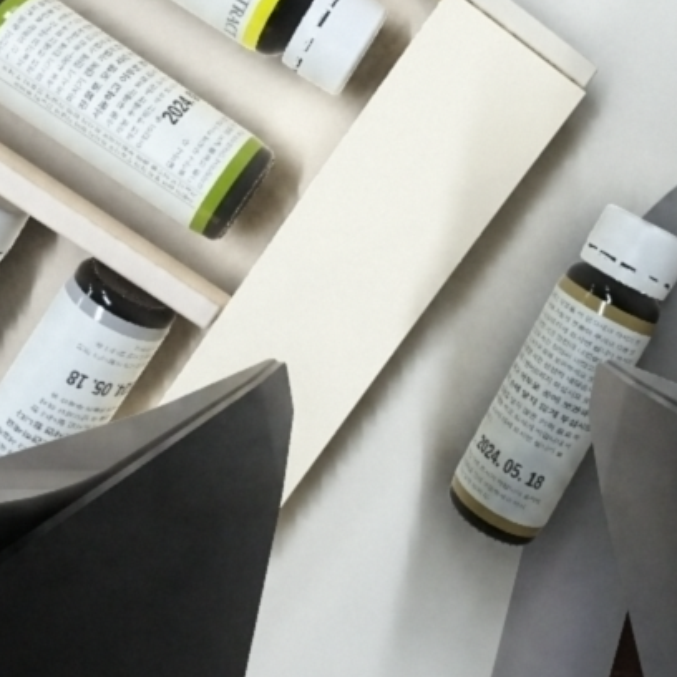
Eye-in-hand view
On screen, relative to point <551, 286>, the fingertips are lower.
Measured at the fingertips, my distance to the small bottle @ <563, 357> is 2.8 in.
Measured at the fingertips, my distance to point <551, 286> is 3.5 in.
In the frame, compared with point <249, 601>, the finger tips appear higher.
